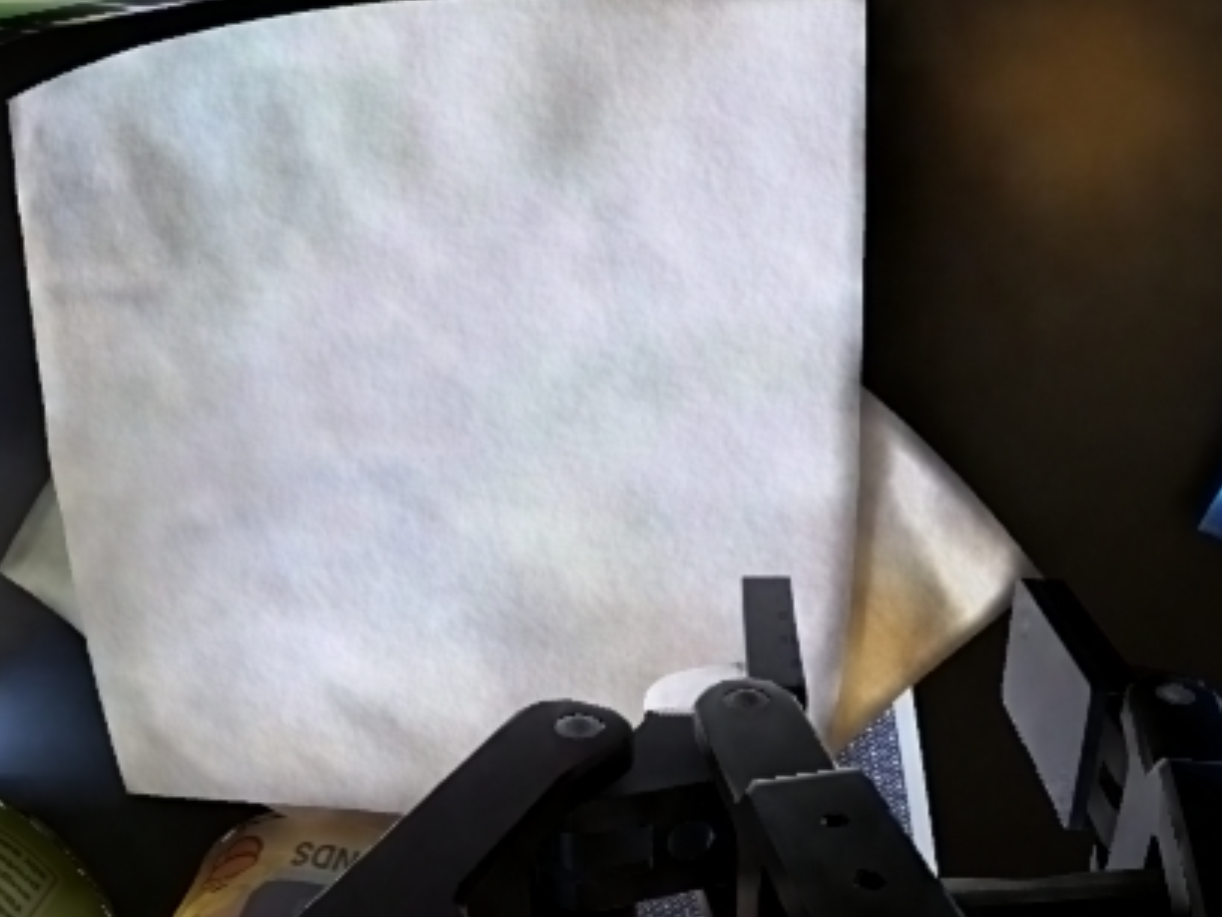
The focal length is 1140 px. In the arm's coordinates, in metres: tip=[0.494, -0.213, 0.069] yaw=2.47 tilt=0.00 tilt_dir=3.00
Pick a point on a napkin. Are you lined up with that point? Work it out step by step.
Napkin: pixel (929, 552)
Spot straight below the gripper: (854, 519)
Error right in the picture ≈ 0.016 m
Error up in the picture ≈ -0.008 m
Picture right, in the arm's axes = (cos(yaw), sin(yaw)) = (cos(2.47), sin(2.47)) = (-0.783, 0.622)
Picture up, in the arm's axes = (-sin(yaw), cos(yaw)) = (-0.622, -0.783)
Move = error right × picture right + error up × picture up = 0.016 × (-0.783, 0.622) + (-0.008) × (-0.622, -0.783) = (-0.008, 0.016) m
New position = tip + move = (0.494, -0.213) + (-0.008, 0.016) = (0.486, -0.197) m
Length of the move = √((-0.008)² + 0.016²) = 0.018 m
Lined up (within 0.02 m)? 0.018 < 0.02, so yes
